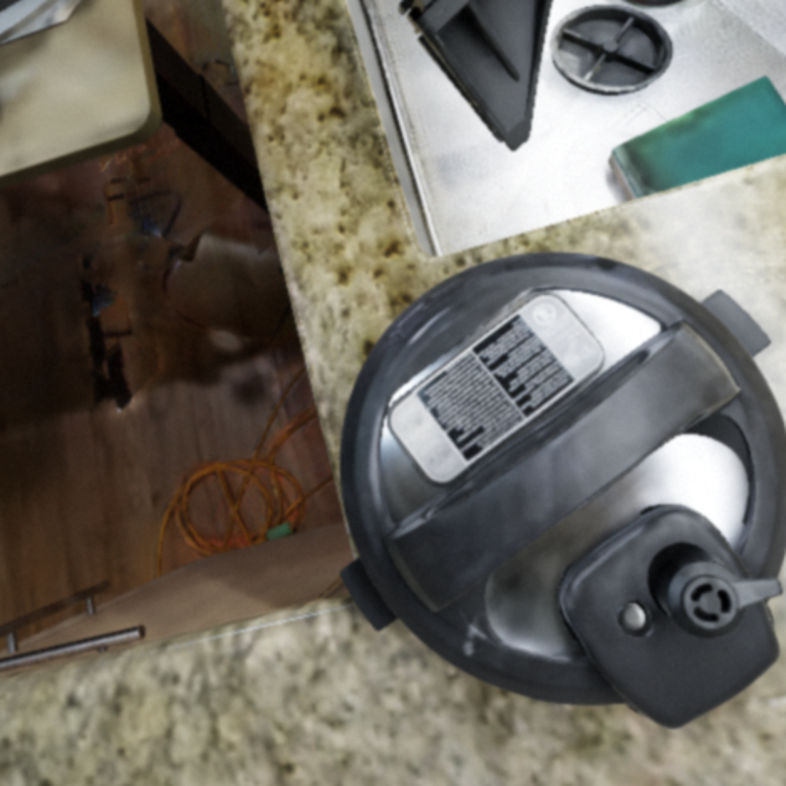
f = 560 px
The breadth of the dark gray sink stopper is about 100 mm.
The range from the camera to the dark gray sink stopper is 497 mm.
